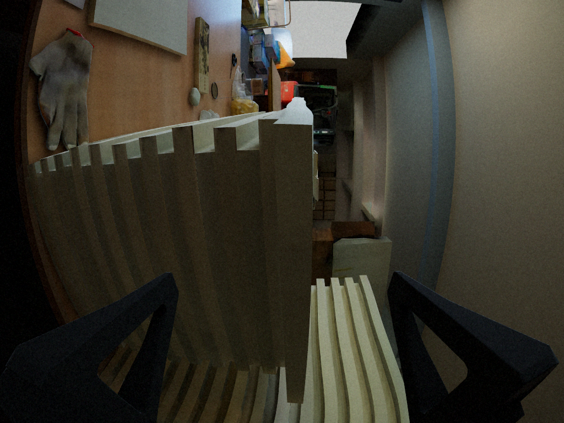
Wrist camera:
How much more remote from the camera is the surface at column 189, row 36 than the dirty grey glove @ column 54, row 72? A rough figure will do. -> 16 inches.
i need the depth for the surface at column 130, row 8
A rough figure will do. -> 13 inches.
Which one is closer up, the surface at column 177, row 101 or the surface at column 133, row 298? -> The surface at column 133, row 298.
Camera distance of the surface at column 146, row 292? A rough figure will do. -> 3 inches.
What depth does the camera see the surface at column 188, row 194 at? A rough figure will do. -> 7 inches.
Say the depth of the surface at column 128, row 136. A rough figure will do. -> 9 inches.
